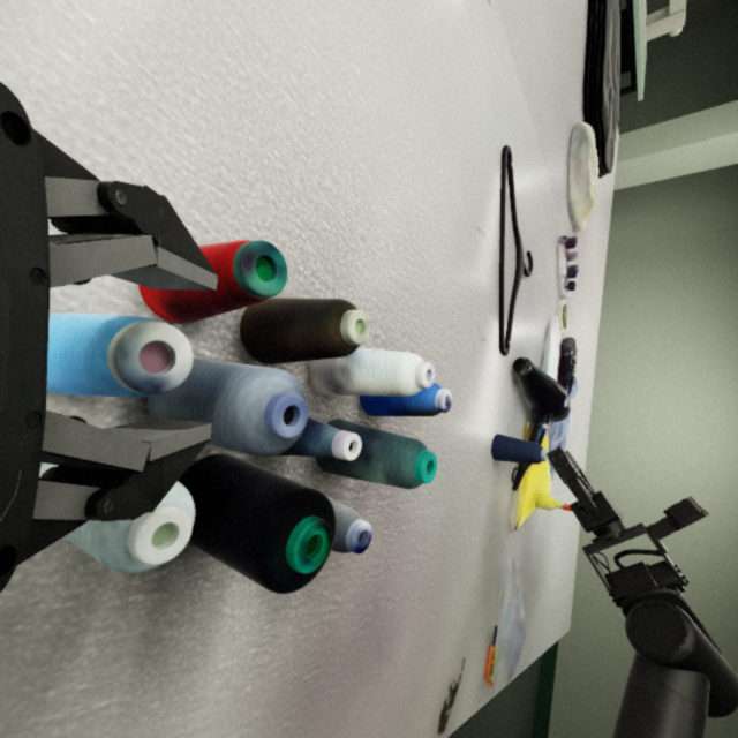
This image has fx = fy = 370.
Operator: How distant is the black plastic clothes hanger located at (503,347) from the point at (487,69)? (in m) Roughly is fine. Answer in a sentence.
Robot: Measured point to point, the point at (487,69) and the black plastic clothes hanger located at (503,347) are 0.49 m apart.
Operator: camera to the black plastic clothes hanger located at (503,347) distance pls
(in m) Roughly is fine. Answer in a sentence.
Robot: The black plastic clothes hanger located at (503,347) is at a depth of 0.73 m.
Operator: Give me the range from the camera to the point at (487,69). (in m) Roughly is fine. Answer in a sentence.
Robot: The photo places the point at (487,69) at a depth of 0.64 m.
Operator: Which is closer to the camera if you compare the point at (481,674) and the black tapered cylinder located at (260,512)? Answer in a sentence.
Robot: Between the black tapered cylinder located at (260,512) and the point at (481,674), the nearer to the camera turns out to be the black tapered cylinder located at (260,512).
